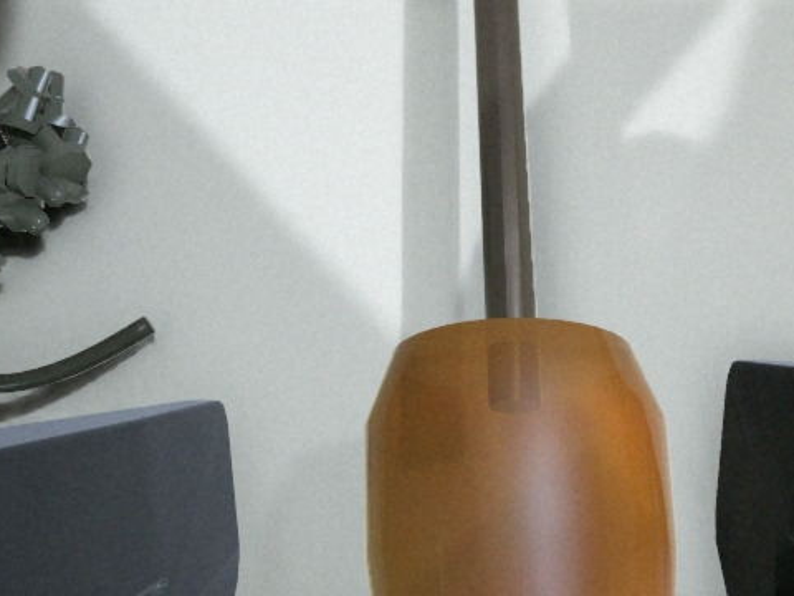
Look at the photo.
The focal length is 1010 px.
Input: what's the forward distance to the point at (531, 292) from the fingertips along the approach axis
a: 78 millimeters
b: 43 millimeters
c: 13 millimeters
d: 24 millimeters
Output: c: 13 millimeters
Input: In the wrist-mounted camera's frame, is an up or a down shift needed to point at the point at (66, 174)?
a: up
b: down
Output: a: up
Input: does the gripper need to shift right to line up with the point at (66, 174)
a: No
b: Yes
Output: a: No
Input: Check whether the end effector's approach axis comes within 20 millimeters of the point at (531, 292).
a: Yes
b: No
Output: a: Yes
